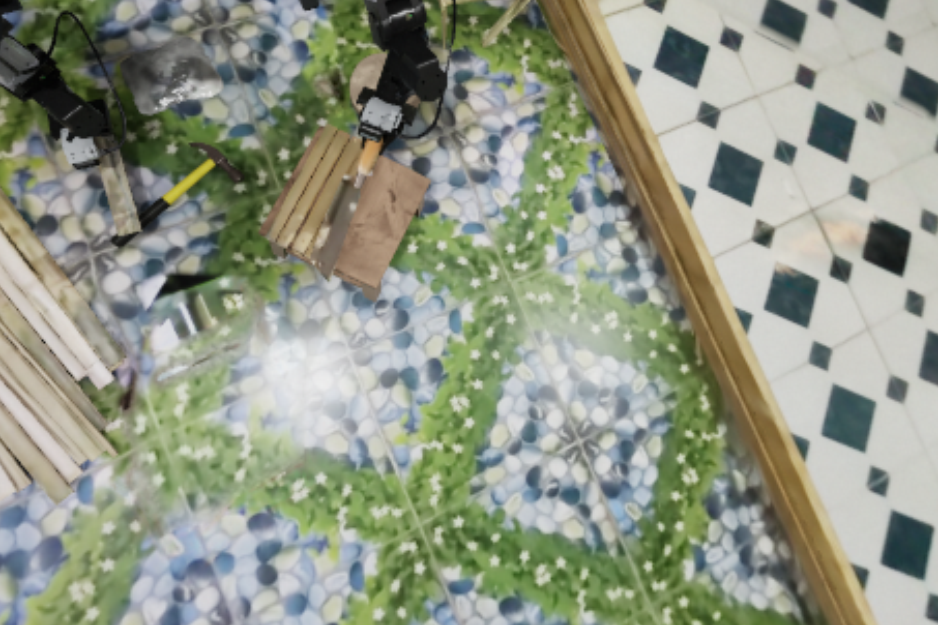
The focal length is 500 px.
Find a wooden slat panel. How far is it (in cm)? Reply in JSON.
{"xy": [346, 158], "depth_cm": 96.8}
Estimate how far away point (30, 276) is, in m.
1.064
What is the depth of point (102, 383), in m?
1.059
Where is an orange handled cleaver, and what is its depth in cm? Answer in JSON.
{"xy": [332, 249], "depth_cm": 93.1}
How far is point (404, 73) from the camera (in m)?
0.795
